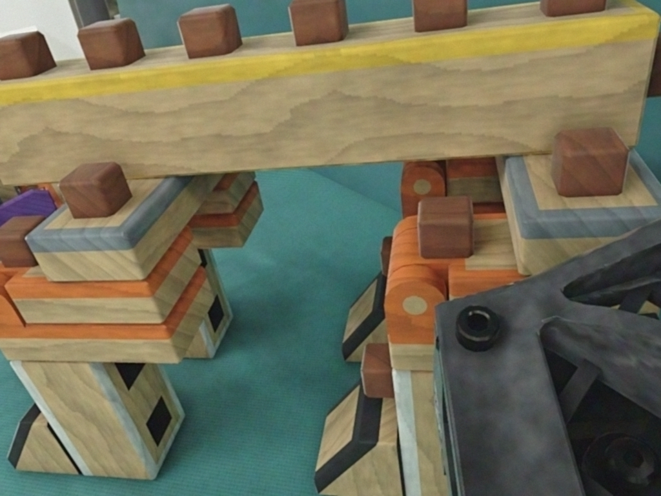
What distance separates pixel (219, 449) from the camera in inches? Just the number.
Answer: 8.2
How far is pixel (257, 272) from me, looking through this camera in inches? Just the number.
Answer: 12.3
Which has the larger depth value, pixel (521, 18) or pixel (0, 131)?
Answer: pixel (0, 131)
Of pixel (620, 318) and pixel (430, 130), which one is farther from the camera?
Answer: pixel (430, 130)
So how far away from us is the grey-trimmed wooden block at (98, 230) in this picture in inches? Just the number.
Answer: 5.4
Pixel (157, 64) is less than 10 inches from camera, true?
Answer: Yes
